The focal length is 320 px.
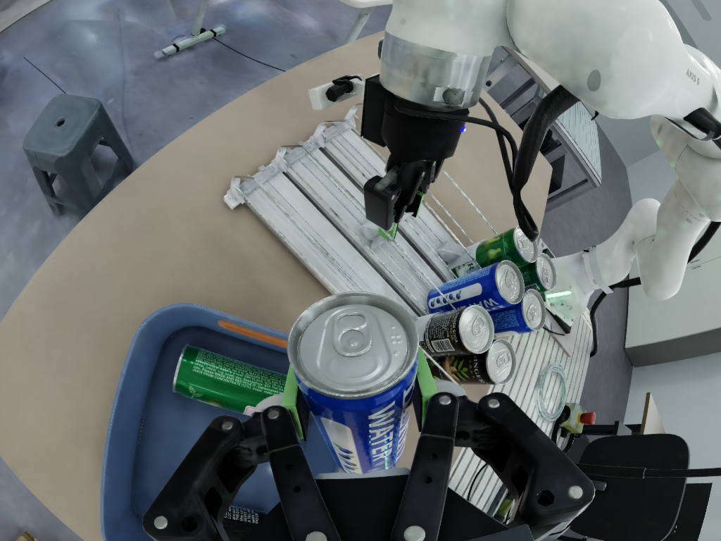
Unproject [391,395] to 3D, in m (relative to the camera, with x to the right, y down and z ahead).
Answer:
(0.011, 0.045, 0.107)

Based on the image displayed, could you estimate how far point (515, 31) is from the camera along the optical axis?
165mm

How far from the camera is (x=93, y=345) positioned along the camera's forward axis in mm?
251

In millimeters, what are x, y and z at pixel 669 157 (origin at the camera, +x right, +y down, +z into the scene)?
(491, -180, 307)

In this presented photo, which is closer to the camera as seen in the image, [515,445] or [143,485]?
[515,445]

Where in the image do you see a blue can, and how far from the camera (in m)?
[377,346], 0.119 m

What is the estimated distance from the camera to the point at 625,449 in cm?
82.8

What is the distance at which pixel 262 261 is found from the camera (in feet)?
1.194

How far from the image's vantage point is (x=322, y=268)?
38.4 cm

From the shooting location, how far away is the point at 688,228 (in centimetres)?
36.6

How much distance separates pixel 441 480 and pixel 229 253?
336mm

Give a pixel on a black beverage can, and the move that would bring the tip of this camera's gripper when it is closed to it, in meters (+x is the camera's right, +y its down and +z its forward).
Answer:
(453, 334), offset (0.096, 0.016, 0.148)

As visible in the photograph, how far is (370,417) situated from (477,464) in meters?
0.639

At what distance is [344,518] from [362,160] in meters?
0.455

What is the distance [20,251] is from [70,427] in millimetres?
1289

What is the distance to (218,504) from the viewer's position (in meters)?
0.086

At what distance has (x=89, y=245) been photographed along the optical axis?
0.897ft

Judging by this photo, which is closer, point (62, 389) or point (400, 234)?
point (62, 389)

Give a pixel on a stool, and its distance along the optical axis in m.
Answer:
[67, 117], 0.630 m

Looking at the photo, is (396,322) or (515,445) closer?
(515,445)

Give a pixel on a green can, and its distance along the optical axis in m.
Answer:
(232,375), 0.266 m
